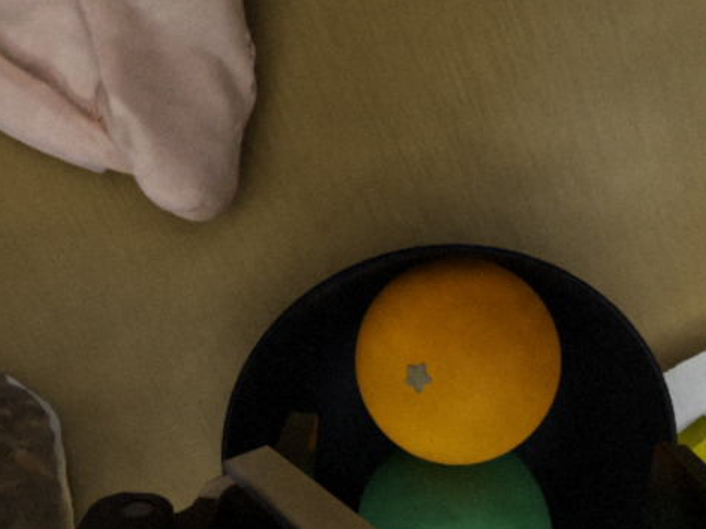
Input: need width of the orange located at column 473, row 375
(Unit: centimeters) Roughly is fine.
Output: 7
